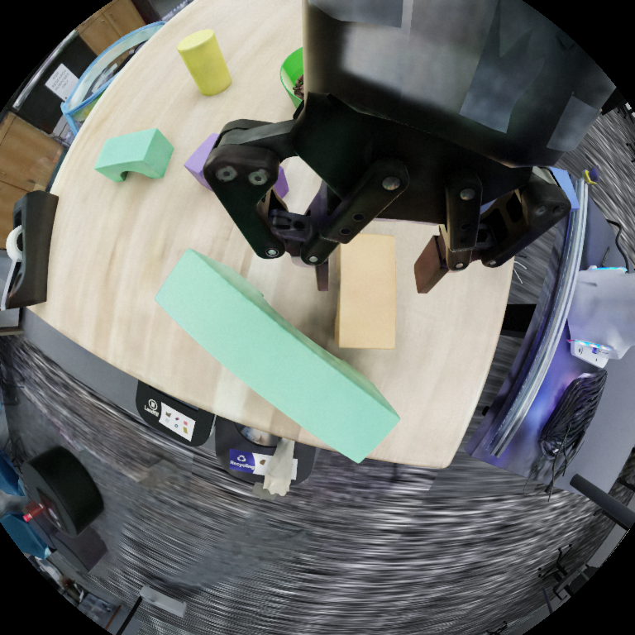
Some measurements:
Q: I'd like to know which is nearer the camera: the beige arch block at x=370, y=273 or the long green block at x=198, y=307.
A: the long green block
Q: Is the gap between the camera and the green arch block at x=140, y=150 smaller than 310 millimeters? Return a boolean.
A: true
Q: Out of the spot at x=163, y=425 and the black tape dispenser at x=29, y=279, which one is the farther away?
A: the spot at x=163, y=425
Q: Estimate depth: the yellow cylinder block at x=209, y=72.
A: 162 millimeters
